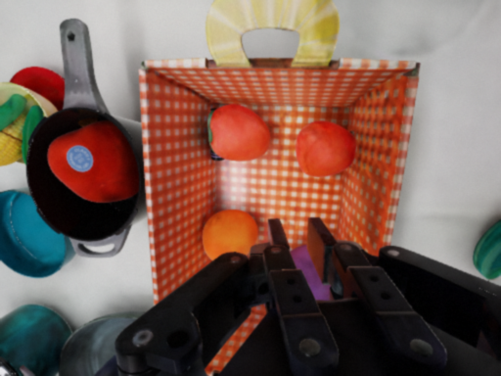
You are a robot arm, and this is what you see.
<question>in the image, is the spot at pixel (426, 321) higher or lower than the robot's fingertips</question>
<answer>lower</answer>
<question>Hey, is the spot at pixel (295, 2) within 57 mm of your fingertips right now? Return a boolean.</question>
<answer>false</answer>
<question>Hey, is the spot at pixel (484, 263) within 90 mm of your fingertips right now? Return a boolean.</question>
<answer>false</answer>
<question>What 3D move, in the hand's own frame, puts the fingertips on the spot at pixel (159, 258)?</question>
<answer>100 mm to the left; 47 mm down; 57 mm forward</answer>
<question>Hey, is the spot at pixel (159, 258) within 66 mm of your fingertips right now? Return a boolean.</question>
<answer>false</answer>
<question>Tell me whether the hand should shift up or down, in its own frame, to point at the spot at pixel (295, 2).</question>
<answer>up</answer>
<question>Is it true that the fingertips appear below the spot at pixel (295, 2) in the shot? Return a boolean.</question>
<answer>true</answer>
